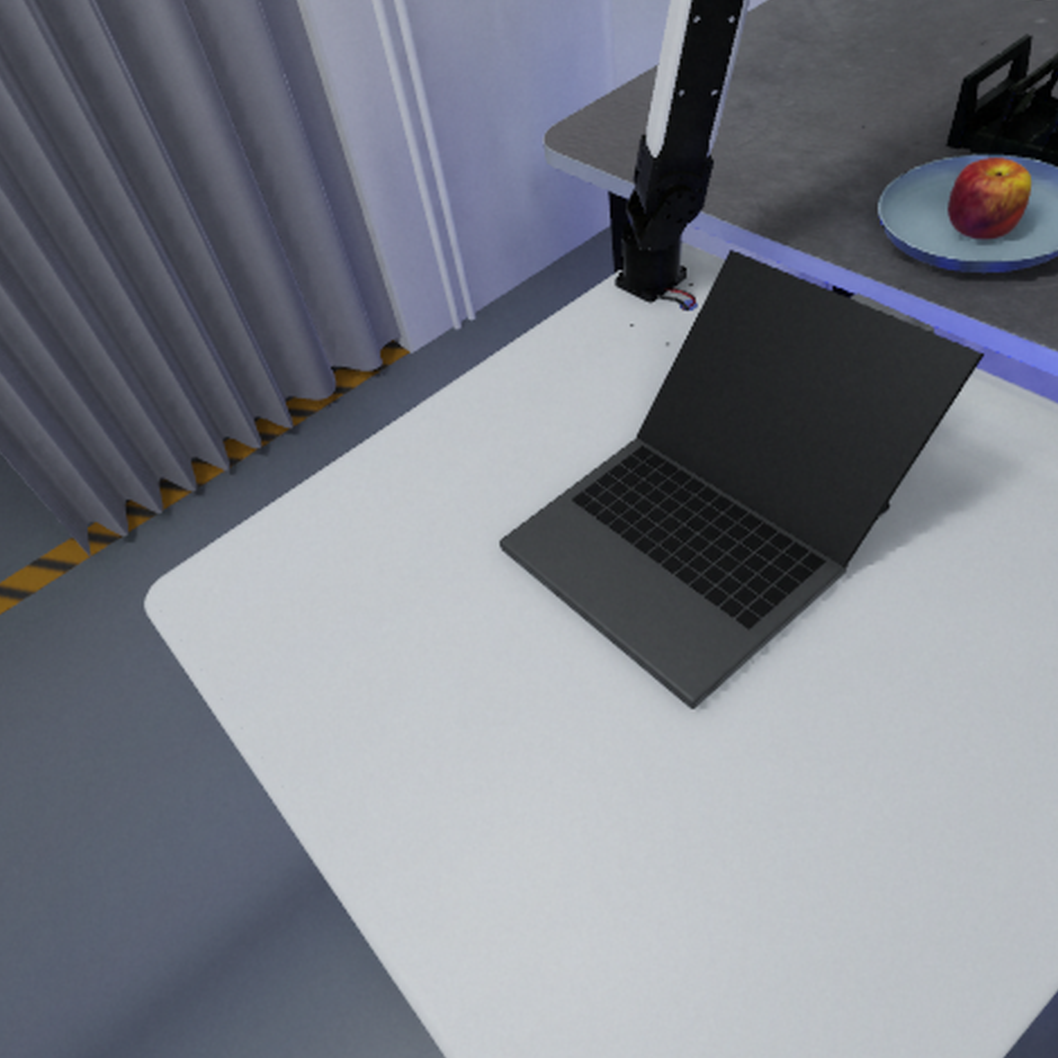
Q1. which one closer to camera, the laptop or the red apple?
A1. the laptop

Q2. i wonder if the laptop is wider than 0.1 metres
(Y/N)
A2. Y

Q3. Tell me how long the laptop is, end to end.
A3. roughly 0.320 metres

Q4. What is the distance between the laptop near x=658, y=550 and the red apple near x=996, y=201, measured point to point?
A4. roughly 0.516 metres

